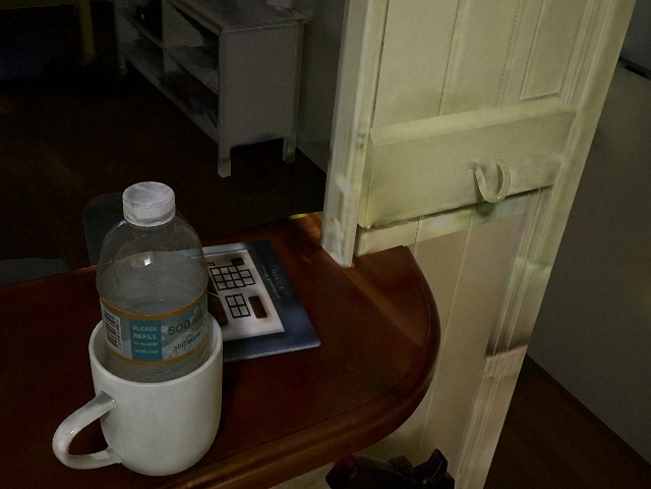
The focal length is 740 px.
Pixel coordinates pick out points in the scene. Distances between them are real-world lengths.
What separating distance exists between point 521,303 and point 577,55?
308 mm

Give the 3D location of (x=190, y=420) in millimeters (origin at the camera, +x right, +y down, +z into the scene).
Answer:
(-84, 110, 462)

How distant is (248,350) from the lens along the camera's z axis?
602mm

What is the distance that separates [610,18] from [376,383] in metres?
0.42

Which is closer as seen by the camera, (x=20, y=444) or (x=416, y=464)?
(x=20, y=444)

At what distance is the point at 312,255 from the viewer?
728 millimetres

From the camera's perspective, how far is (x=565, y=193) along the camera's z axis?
2.686ft

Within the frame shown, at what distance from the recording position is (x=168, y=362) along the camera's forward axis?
1.440ft

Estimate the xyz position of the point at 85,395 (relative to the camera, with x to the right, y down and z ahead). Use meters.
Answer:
(-0.179, 0.113, 0.552)

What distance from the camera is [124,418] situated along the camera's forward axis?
1.482 feet

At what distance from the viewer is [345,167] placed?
66.3 cm

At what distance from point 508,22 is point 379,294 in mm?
273

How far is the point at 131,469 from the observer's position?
1.596 ft

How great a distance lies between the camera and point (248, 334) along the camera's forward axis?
0.62 m

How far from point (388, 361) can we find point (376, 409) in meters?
0.05

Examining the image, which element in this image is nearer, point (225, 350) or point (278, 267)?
point (225, 350)

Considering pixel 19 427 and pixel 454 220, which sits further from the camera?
pixel 454 220
